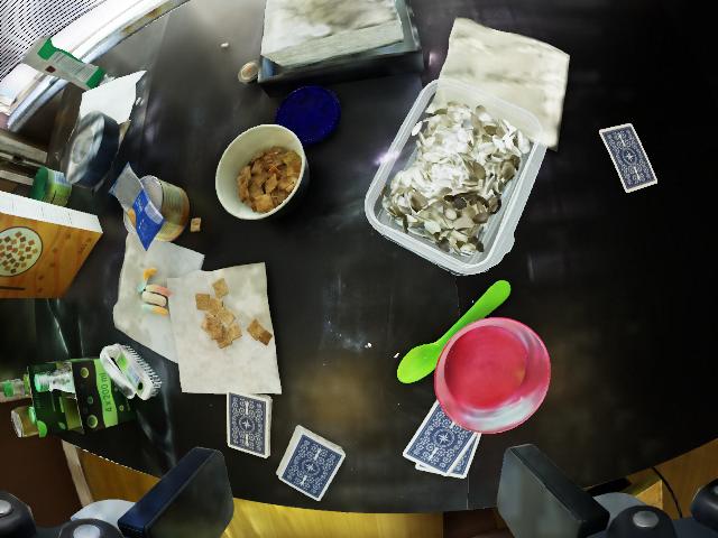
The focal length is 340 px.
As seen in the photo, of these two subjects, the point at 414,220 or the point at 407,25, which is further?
the point at 407,25

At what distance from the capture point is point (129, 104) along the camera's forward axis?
50.3cm

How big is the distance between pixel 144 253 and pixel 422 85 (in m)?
0.48

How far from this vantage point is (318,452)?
374mm

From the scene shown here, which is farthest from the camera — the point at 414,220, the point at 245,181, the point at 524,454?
the point at 245,181

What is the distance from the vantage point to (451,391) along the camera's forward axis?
351 mm

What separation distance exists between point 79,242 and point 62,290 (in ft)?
0.47

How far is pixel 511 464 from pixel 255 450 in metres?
0.42

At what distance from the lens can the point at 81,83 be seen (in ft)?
1.73

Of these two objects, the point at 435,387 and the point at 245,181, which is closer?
the point at 435,387

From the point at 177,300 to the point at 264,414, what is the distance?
19.9cm

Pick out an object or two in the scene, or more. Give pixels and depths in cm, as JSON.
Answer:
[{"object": "scrub brush", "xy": [128, 387], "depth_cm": 38.4}, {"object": "serviette", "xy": [245, 281], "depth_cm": 41.2}, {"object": "pink bowl", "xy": [481, 376], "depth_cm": 34.6}]

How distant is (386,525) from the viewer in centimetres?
104.5

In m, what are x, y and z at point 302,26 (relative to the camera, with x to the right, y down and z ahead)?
(-0.070, -0.299, 0.340)

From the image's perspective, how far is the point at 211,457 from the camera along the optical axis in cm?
6.5

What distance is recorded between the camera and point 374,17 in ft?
1.08

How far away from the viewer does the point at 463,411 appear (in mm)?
332

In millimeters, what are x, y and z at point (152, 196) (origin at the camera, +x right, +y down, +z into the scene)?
(-284, -99, 399)
